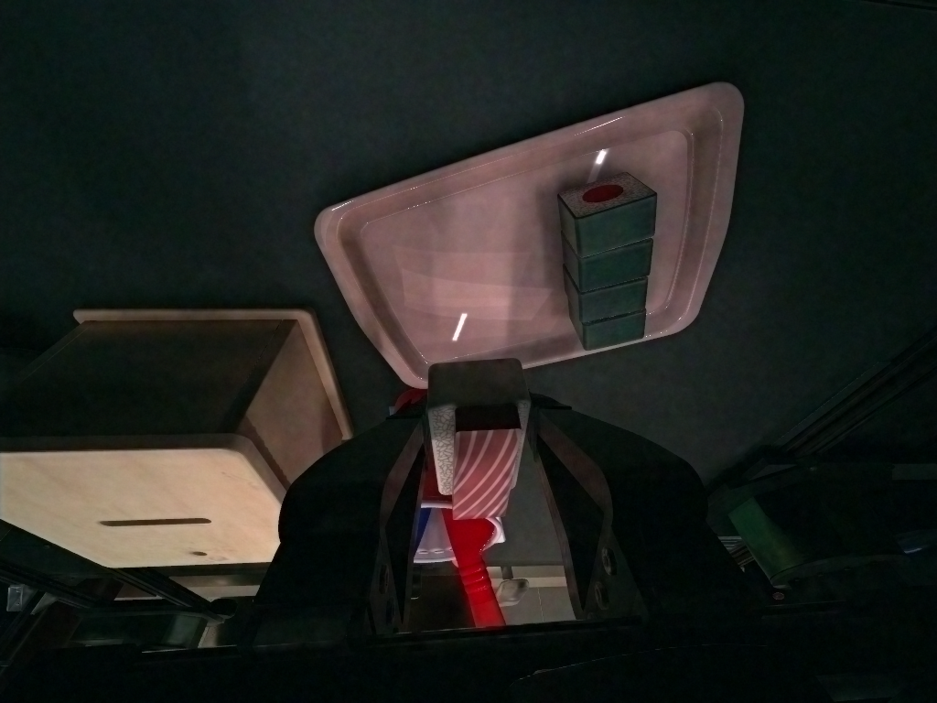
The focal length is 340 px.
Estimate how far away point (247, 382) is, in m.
0.183
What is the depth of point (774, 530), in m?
0.377
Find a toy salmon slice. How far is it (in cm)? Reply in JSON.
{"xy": [482, 436], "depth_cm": 12.2}
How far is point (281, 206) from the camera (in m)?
0.187
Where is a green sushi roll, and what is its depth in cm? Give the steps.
Position in the image: (604, 223)
Opposite edges: (561, 227), (656, 198)
Size in the image = √((656 − 561)² + (227 − 198)²) = 99 px
Physical size ≈ 4.8 cm
Distance from the camera = focal length × physical size ÷ size in the image = 340 × 4.8 ÷ 99 = 16.5 cm
